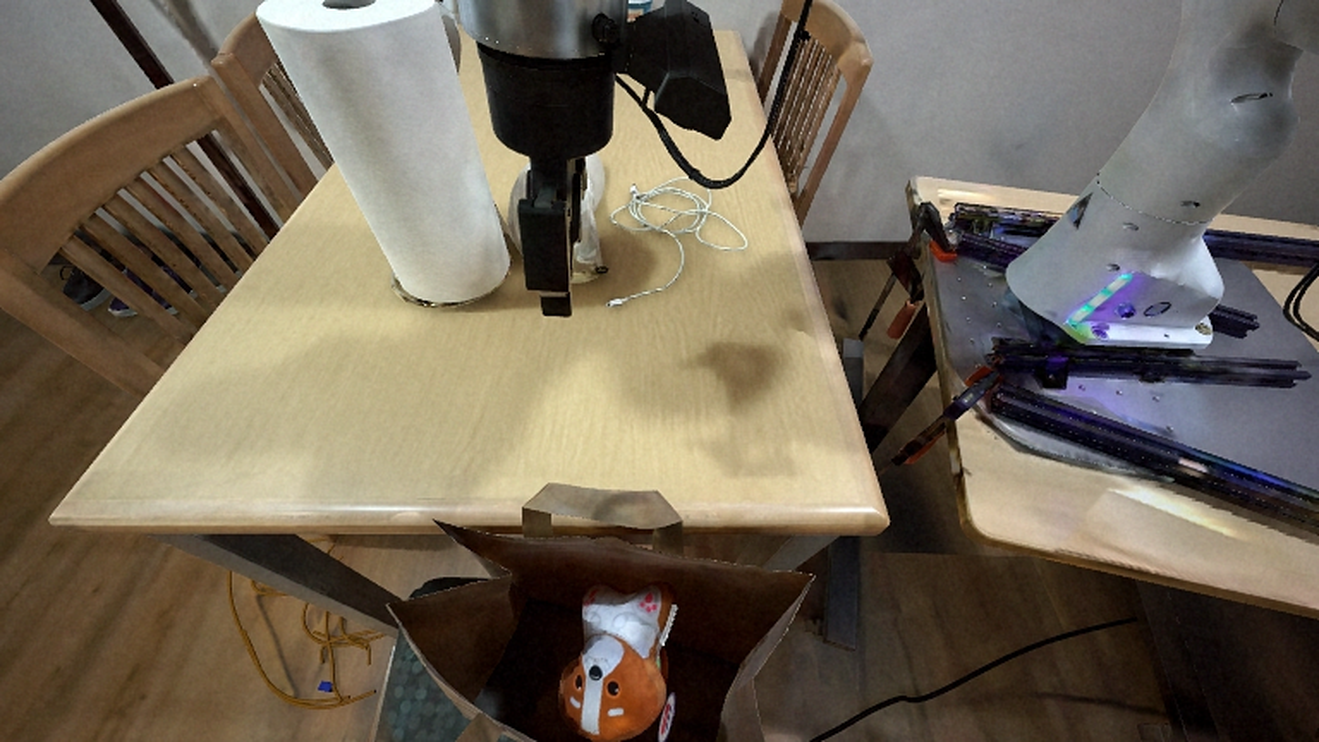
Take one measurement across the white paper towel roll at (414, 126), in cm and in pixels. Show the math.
True span ≈ 13.7 cm
Edge pixels: (338, 167), (465, 99)
Apparent span = √((465 - 338)² + (167 - 99)²) = 144 px
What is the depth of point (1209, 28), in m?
0.411
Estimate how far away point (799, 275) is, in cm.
64.4
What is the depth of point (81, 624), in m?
1.044
